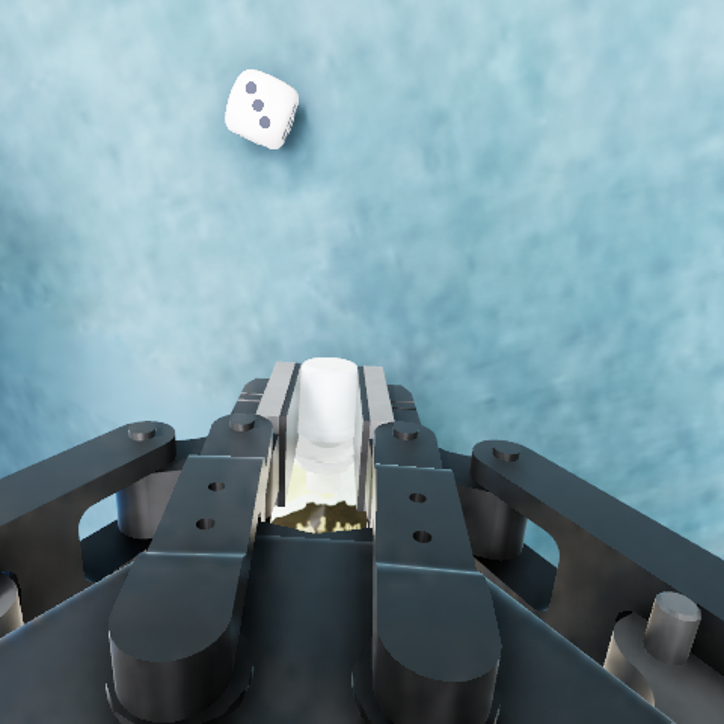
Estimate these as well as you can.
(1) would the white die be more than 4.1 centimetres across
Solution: no
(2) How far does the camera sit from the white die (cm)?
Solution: 17
